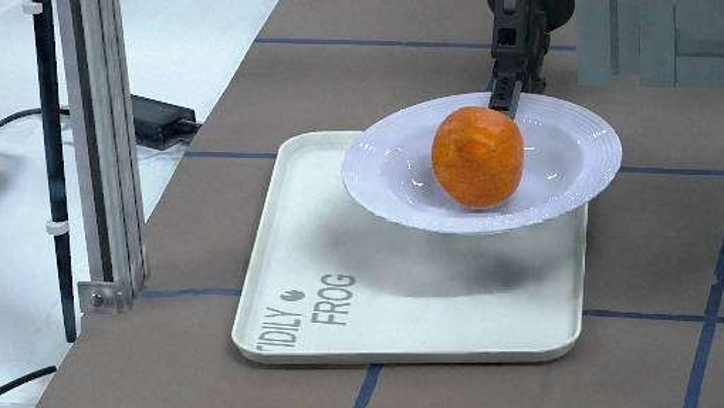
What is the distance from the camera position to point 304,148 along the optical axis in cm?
261.6

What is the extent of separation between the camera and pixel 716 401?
221.5cm

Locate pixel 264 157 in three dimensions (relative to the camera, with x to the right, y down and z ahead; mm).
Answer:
(-83, -40, 2621)

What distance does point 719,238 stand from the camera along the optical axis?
2437 millimetres

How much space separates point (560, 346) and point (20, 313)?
53.1 centimetres

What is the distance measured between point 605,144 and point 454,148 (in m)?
0.125

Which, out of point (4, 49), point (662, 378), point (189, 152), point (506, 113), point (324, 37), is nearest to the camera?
point (662, 378)

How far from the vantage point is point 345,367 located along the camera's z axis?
2293 mm

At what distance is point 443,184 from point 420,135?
8.7cm

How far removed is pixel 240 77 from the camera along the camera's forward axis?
2.770 meters

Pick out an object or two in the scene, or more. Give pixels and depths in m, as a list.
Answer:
- orange [469,145]: 2.359 m

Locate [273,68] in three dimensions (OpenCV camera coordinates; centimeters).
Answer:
(-8.1, -12.3, 278.2)

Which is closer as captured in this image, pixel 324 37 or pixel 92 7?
pixel 92 7

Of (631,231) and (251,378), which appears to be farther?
(631,231)

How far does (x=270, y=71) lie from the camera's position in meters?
2.777

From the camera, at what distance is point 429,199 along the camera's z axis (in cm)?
241.3

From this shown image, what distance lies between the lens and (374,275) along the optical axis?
240.9cm

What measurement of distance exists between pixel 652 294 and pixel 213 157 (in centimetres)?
45.5
